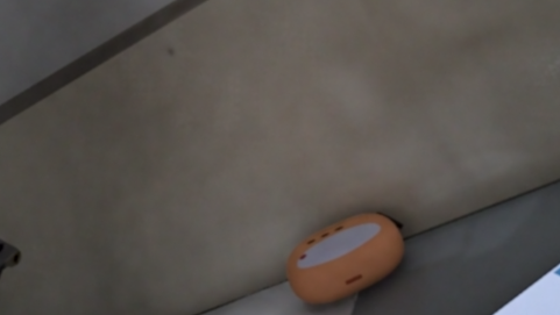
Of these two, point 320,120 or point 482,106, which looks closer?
point 482,106

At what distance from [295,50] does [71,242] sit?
8.92 inches

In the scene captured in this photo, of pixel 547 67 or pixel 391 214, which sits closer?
pixel 547 67

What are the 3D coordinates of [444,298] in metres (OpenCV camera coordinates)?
(0.080, 0.068, 0.351)

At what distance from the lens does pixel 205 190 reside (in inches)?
18.49

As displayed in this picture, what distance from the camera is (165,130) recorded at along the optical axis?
462 mm

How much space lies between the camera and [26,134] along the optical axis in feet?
1.637

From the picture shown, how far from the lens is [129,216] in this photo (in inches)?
19.61

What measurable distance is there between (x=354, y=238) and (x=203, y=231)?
12.4 cm

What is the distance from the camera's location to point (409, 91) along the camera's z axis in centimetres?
39.9

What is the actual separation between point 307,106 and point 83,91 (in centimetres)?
15.2

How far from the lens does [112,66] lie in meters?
0.456

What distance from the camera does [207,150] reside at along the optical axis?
457mm

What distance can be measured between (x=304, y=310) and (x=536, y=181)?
0.495 ft

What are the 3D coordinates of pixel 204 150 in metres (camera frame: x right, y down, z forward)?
(-0.047, -0.005, 0.458)

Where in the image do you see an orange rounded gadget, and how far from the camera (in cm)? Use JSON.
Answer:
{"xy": [363, 250], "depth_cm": 39.2}

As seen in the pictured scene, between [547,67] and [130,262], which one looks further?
[130,262]

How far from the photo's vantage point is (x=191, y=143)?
1.507 ft
